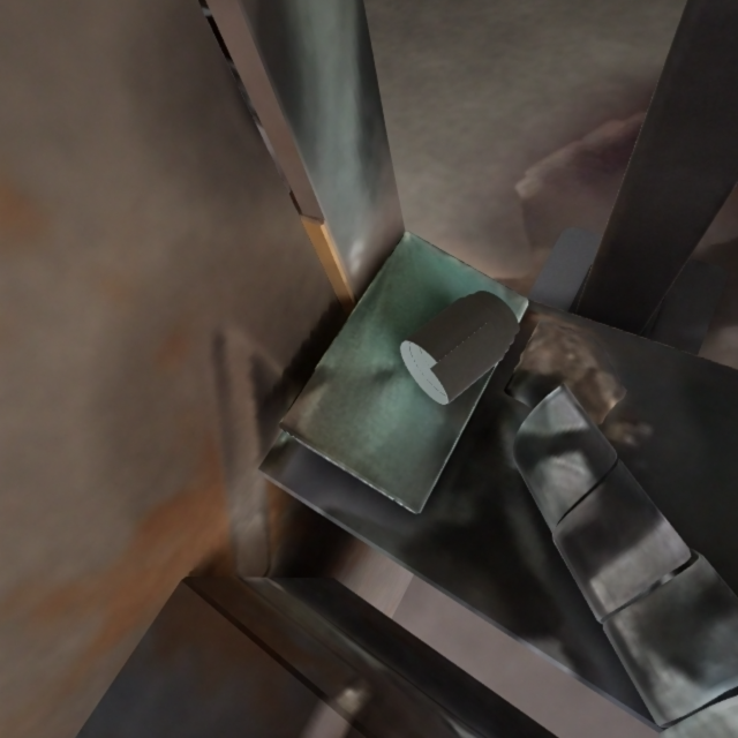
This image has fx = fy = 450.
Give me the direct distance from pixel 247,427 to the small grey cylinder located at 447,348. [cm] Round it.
10
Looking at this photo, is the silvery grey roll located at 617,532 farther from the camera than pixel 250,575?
no
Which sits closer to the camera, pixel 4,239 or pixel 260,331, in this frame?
pixel 4,239
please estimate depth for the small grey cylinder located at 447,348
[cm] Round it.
18
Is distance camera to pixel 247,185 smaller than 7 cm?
no
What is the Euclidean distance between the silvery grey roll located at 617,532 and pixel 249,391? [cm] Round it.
16
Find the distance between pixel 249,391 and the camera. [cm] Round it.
20
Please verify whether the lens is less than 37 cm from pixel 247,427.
yes
